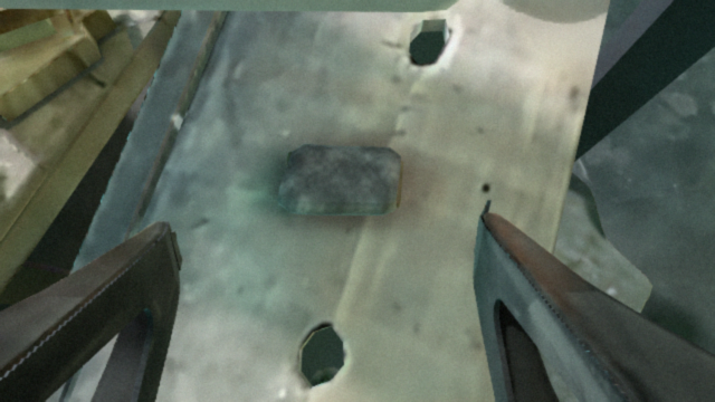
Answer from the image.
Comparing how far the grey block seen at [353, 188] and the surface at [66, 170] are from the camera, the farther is the surface at [66, 170].
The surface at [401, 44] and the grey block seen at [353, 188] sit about 6 cm from each other.
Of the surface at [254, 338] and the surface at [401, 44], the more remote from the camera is the surface at [401, 44].
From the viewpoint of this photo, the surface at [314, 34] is 19 cm away.
